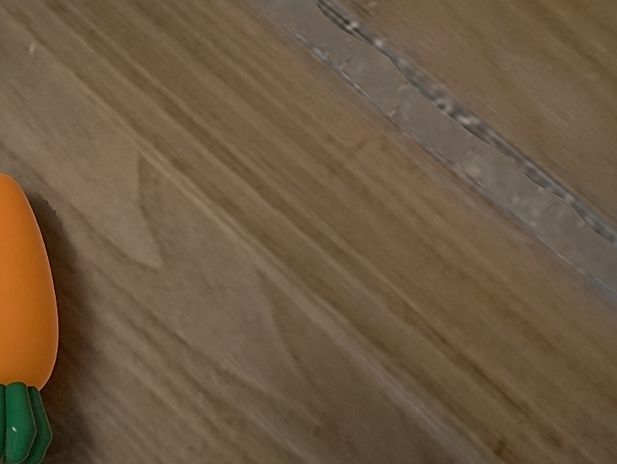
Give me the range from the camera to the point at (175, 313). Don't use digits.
Thirty-one centimetres.
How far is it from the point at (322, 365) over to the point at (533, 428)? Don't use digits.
Seven centimetres.
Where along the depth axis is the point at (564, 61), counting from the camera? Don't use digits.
Thirty-four centimetres.
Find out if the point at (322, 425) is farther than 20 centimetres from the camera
Yes.
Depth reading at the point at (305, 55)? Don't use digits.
Thirty-four centimetres.
